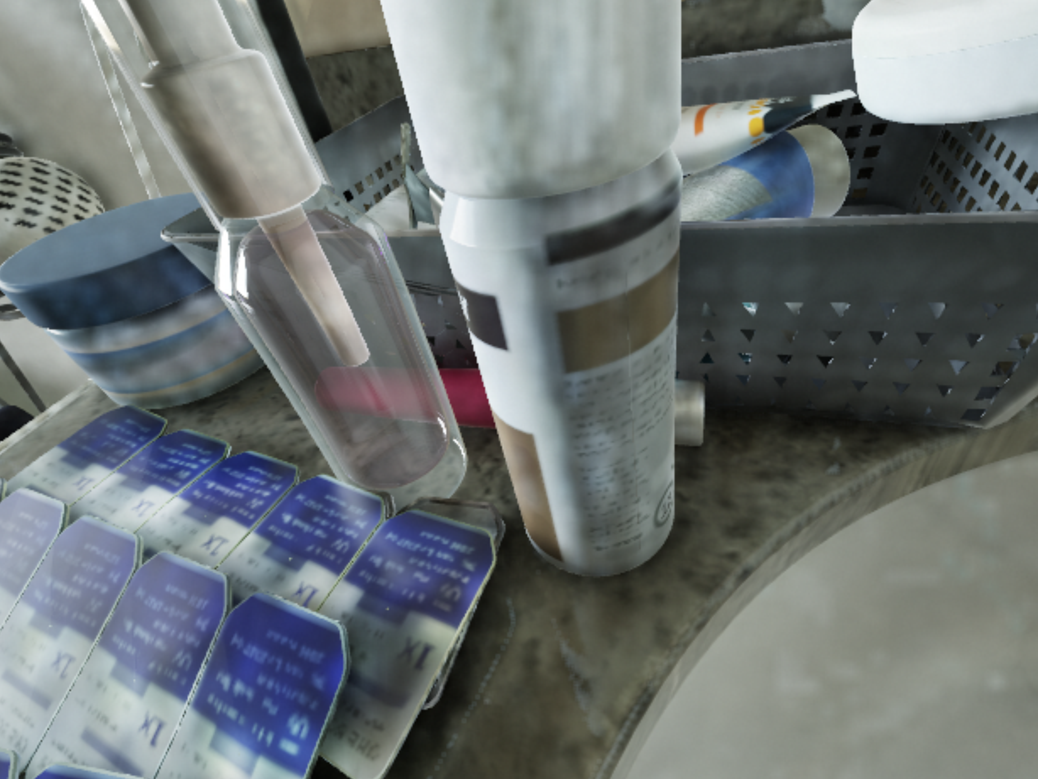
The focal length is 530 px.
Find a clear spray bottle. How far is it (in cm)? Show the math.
Location: (369, 354)
Opposite edges: (280, 386), (423, 329)
Size in pixels = √((423 - 280)² + (386 - 329)²) = 154 px
True size ≈ 3.1 cm
Depth = focal length × true size / size in pixels = 530 × 3.1 / 154 = 10.7 cm
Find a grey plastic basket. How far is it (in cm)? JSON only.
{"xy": [1033, 257], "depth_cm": 9.1}
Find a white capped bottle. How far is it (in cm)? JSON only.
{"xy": [599, 325], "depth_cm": 7.3}
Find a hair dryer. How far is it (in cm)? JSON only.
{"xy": [51, 198], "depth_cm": 36.7}
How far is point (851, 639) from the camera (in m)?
0.18
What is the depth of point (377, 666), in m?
0.09
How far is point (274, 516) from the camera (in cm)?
12.2
